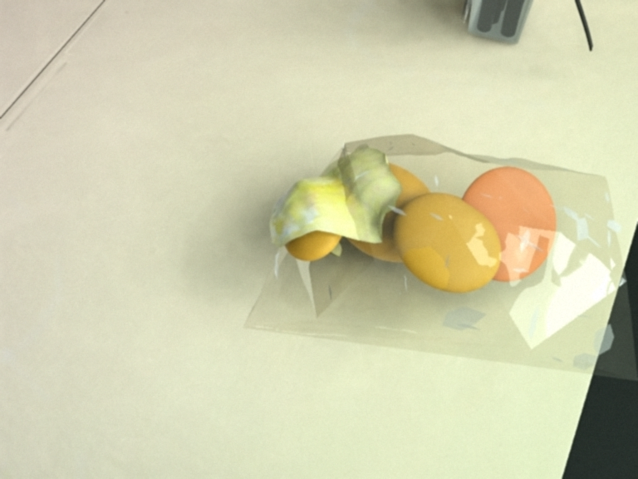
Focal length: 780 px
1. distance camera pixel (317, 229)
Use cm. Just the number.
41.0
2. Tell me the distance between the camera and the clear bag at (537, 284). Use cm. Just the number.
39.7
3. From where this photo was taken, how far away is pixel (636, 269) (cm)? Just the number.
138.6
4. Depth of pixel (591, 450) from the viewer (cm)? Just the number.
121.5
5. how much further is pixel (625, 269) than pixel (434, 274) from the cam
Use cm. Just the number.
98.1
